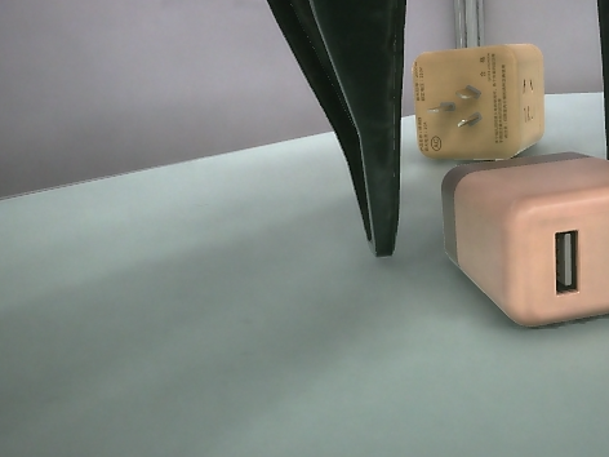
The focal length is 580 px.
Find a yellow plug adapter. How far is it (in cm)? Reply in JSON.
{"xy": [453, 88], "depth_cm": 29.6}
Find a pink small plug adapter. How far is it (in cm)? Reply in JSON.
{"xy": [543, 269], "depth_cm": 10.9}
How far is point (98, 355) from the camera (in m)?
0.120
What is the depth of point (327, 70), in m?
0.128
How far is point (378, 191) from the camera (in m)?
0.128
